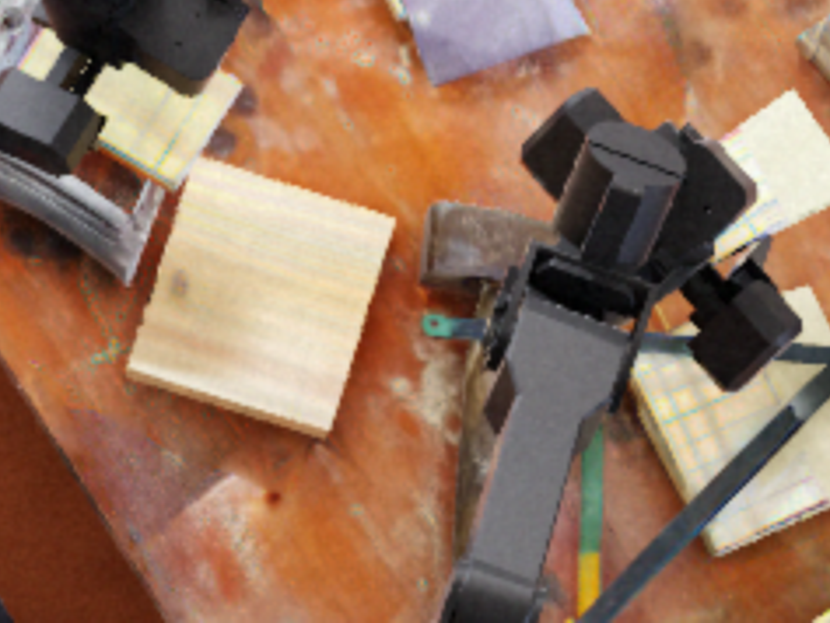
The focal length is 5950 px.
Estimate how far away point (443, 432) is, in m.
3.440
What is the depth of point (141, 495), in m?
3.391
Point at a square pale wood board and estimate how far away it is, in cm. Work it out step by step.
Position in the image: (271, 341)
Opposite edges: (224, 409), (295, 185)
Size in pixels = √((295 - 224)² + (409 - 185)²) = 235 px
Real size ≈ 13.8 cm
Distance = focal length · real size / size in pixels = 5950 · 13.8 / 235 = 349.4 cm
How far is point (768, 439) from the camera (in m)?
3.447
